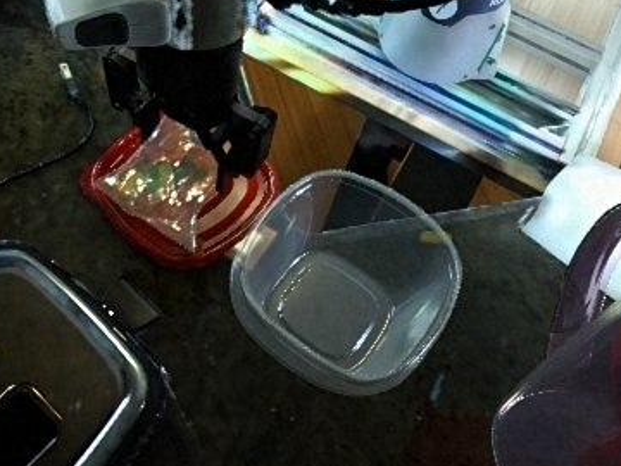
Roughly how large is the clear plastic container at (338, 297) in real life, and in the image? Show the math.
Actual span: about 15.6 cm
Edges: (257, 219), (432, 344)
Apparent span = sqrt((432 - 257)^2 + (344 - 219)^2) = 215 px
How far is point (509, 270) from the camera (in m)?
0.568
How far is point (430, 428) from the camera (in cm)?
48.3
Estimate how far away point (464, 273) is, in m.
0.561
